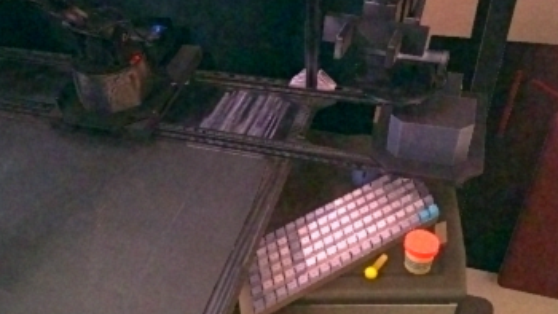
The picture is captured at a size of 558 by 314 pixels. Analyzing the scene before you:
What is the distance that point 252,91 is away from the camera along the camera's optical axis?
3.531ft

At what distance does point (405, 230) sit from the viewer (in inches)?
36.64

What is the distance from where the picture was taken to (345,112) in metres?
1.111

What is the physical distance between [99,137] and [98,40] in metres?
0.168

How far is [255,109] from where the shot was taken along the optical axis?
1.034 metres

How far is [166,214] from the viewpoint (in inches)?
33.00

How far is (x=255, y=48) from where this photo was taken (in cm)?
109.3

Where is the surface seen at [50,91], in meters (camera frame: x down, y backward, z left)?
(-0.129, -1.100, 0.447)

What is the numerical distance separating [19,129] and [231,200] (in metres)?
0.437

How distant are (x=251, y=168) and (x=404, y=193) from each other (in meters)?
0.257

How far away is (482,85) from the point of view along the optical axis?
1268 millimetres

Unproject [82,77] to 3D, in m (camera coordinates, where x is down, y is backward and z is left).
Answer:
(-0.131, -0.923, 0.320)

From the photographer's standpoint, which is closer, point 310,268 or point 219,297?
point 219,297

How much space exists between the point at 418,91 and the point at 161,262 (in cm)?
41.7

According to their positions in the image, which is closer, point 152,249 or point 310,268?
point 152,249

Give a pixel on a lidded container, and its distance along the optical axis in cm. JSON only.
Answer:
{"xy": [415, 262], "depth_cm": 87.5}

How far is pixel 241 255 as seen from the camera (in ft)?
2.557
